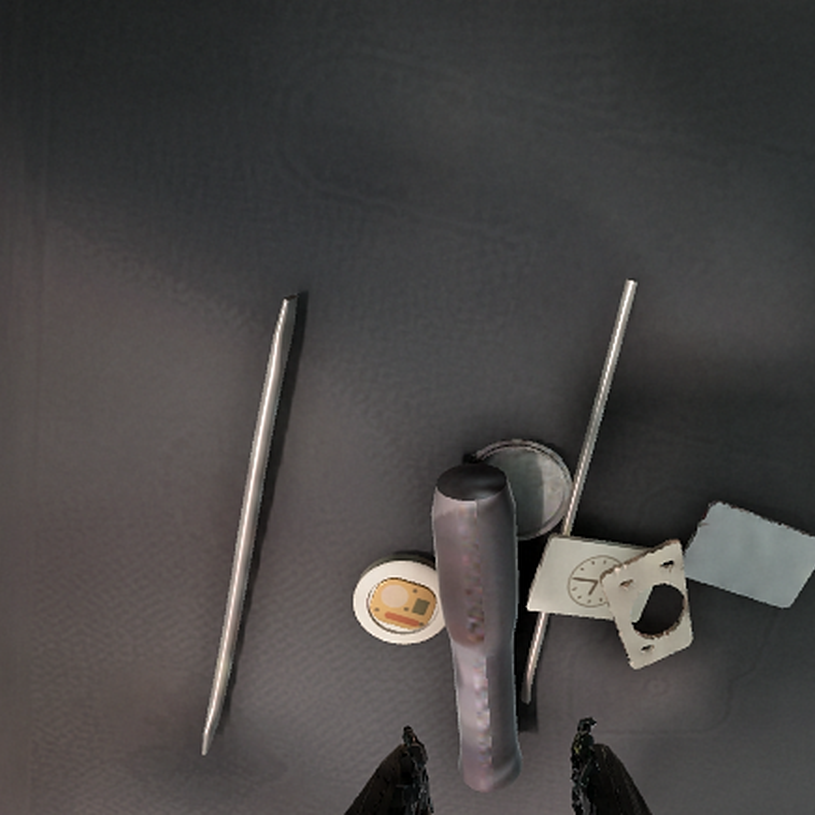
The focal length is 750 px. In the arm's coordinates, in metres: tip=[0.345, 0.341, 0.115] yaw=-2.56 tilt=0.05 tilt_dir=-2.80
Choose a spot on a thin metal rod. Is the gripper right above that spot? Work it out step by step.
Thin metal rod: pixel (587, 442)
Spot straight below the gripper: (498, 617)
Offset right in the picture ≈ 0.019 m
Offset up in the picture ≈ 0.031 m
Picture right, in the arm's axes = (cos(yaw), sin(yaw)) = (cos(-2.56), sin(-2.56)) = (-0.836, -0.549)
Picture up, in the arm's axes = (-sin(yaw), cos(yaw)) = (0.549, -0.836)
Move = offset right × picture right + offset up × picture up = 0.019 × (-0.836, -0.549) + 0.031 × (0.549, -0.836) = (0.001, -0.036) m
Goal = tip + move = (0.345, 0.341) + (0.001, -0.036) = (0.346, 0.305) m
Length of the move = √(0.001² + (-0.036)²) = 0.036 m
Lined up (within 0.02 m)? 0.036 ≥ 0.02, so no
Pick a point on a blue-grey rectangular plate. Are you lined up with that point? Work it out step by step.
Blue-grey rectangular plate: pixel (754, 559)
Spot straight below the gripper: (498, 617)
Offset right in the picture ≈ 0.058 m
Offset up in the picture ≈ 0.001 m
Picture right, in the arm's axes = (cos(yaw), sin(yaw)) = (cos(-2.56), sin(-2.56)) = (-0.836, -0.549)
Picture up, in the arm's axes = (-sin(yaw), cos(yaw)) = (0.549, -0.836)
Move = offset right × picture right + offset up × picture up = 0.058 × (-0.836, -0.549) + 0.001 × (0.549, -0.836) = (-0.048, -0.033) m
Goal = tip + move = (0.345, 0.341) + (-0.048, -0.033) = (0.297, 0.308) m
Length of the move = √((-0.048)² + (-0.033)²) = 0.058 m
Lined up (within 0.02 m)? 0.058 ≥ 0.02, so no
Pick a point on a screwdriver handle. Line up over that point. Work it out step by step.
Screwdriver handle: pixel (492, 591)
Spot straight below the gripper: (498, 617)
Offset right in the picture ≈ -0.001 m
Offset up in the picture ≈ 0.007 m
Picture right, in the arm's axes = (cos(yaw), sin(yaw)) = (cos(-2.56), sin(-2.56)) = (-0.836, -0.549)
Picture up, in the arm's axes = (-sin(yaw), cos(yaw)) = (0.549, -0.836)
Move = offset right × picture right + offset up × picture up = -0.001 × (-0.836, -0.549) + 0.007 × (0.549, -0.836) = (0.005, -0.005) m
Goal = tip + move = (0.345, 0.341) + (0.005, -0.005) = (0.350, 0.336) m
Length of the move = √(0.005² + (-0.005)²) = 0.007 m
Already lined up (within 0.02 m)? 0.007 < 0.02, so yes
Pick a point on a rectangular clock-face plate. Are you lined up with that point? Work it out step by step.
Rectangular clock-face plate: pixel (567, 578)
Spot straight below the gripper: (498, 617)
Offset right in the picture ≈ 0.016 m
Offset up in the picture ≈ 0.000 m
Picture right, in the arm's axes = (cos(yaw), sin(yaw)) = (cos(-2.56), sin(-2.56)) = (-0.836, -0.549)
Picture up, in the arm's axes = (-sin(yaw), cos(yaw)) = (0.549, -0.836)
Move = offset right × picture right + offset up × picture up = 0.016 × (-0.836, -0.549) + 0.000 × (0.549, -0.836) = (-0.013, -0.009) m
Goal = tip + move = (0.345, 0.341) + (-0.013, -0.009) = (0.332, 0.332) m
Length of the move = √((-0.013)² + (-0.009)²) = 0.016 m
Lined up (within 0.02 m)? 0.016 < 0.02, so yes
